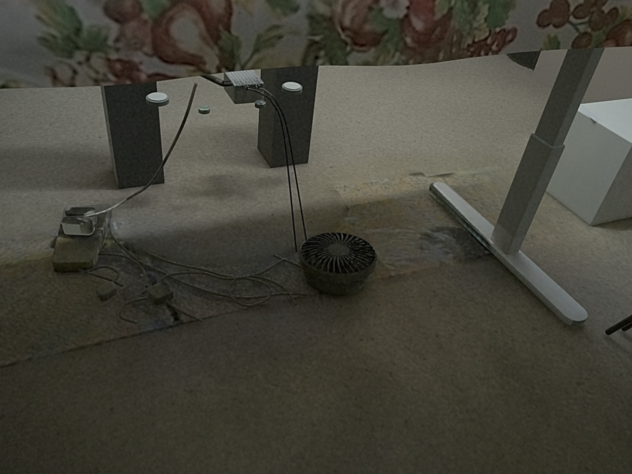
**Question:** Which of the spot at <461, 153> or the spot at <462, 319> is the shorter distance from the camera?
**Answer:** The spot at <462, 319> is closer.

**Question:** How far is the spot at <42, 343> from me, looking through this camera?
**Answer:** Somewhere near 4.0 ft.

**Question:** I'm wondering how far the spot at <403, 43> is from the spot at <104, 294>.
**Answer:** 3.3 ft or so.

